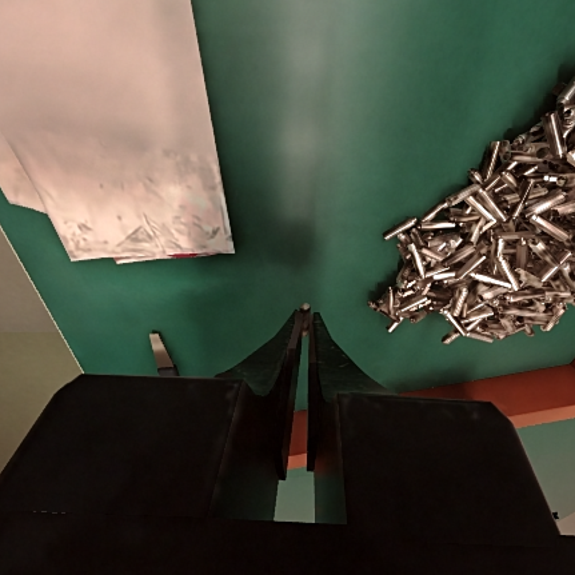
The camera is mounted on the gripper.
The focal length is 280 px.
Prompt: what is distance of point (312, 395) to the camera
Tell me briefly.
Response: Seen from the camera, point (312, 395) lies at a depth of 3.3 in.

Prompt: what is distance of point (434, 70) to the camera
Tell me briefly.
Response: Seen from the camera, point (434, 70) lies at a depth of 4.0 in.

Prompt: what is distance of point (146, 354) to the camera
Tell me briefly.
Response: Seen from the camera, point (146, 354) lies at a depth of 8.9 in.

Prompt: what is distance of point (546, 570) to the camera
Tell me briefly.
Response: Seen from the camera, point (546, 570) lies at a depth of 1.0 in.

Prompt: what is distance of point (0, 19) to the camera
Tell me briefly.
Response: Seen from the camera, point (0, 19) lies at a depth of 3.8 in.

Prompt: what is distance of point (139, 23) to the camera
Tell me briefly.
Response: Seen from the camera, point (139, 23) lies at a depth of 3.8 in.

